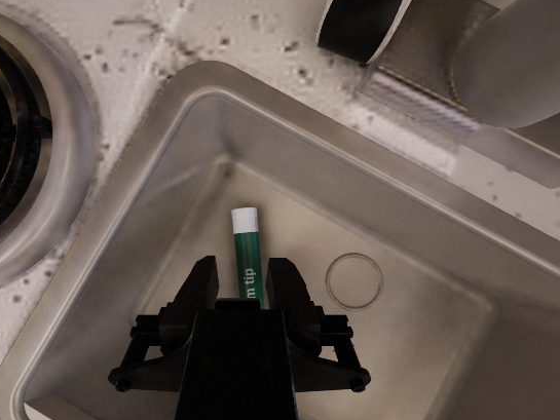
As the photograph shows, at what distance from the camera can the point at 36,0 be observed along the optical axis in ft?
0.355

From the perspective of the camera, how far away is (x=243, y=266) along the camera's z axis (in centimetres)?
15.4

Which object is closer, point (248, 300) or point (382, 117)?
point (248, 300)

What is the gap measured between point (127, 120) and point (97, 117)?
0.015 meters

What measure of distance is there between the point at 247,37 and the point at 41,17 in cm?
10.0

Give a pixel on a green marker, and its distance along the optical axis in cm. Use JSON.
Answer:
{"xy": [250, 235], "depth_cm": 15.7}

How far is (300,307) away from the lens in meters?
0.107

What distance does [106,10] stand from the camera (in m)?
0.112

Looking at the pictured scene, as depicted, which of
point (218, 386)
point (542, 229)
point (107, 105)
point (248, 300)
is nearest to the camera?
point (218, 386)

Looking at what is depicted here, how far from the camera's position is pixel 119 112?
0.351ft

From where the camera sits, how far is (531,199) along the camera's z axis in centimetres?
12.8

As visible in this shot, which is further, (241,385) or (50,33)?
(50,33)

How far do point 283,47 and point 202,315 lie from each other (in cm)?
12.3

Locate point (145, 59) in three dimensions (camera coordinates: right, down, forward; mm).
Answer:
(-67, -71, 112)

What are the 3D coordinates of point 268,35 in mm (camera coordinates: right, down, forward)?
(-9, -82, 122)

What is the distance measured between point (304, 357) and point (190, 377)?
43 millimetres

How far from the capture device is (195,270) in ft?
0.400

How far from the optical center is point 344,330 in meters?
0.110
